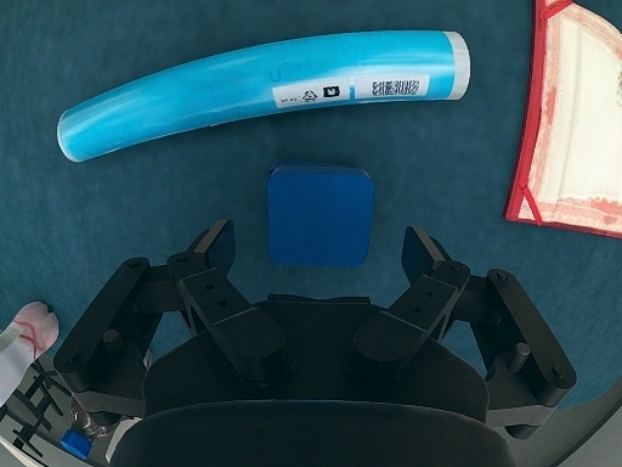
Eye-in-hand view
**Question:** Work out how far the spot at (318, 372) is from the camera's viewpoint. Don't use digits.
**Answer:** sixty-three millimetres

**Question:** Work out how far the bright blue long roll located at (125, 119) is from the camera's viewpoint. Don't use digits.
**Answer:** one hundred sixty-nine millimetres

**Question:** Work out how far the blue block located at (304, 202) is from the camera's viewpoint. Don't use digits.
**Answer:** one hundred seventy-eight millimetres

